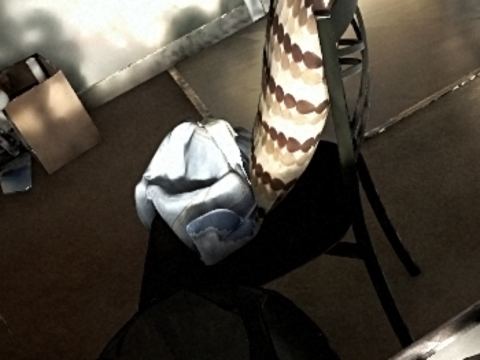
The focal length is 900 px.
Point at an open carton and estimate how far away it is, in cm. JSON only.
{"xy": [51, 143], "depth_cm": 319.8}
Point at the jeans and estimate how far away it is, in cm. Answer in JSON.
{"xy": [205, 162], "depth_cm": 170.6}
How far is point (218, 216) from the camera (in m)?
1.563
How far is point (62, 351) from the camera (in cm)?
241.4
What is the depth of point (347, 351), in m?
2.087
